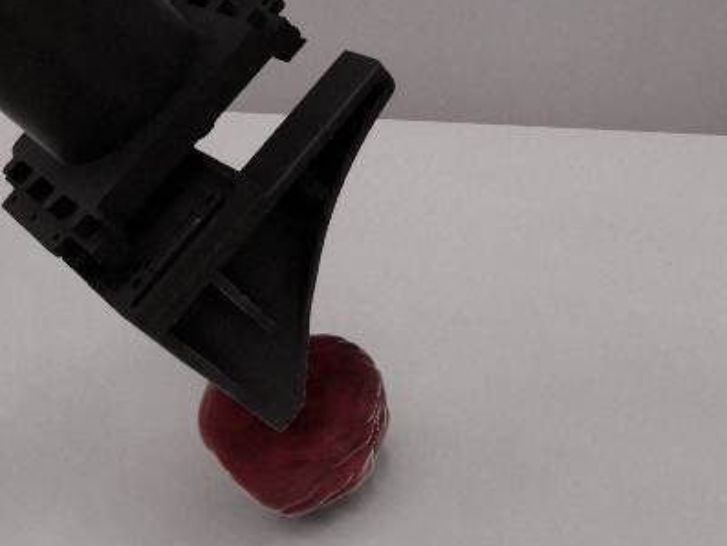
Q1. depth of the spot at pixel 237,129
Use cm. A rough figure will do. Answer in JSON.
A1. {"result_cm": 83}

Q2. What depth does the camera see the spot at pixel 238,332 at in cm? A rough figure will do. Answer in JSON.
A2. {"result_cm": 32}

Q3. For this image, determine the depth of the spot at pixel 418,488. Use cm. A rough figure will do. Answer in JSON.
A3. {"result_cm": 44}

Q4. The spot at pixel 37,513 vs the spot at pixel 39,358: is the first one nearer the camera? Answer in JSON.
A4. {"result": true}

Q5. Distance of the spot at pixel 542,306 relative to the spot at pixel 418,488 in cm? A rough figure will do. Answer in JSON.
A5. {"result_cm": 16}

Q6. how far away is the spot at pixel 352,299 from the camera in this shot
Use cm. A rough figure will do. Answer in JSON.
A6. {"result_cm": 58}

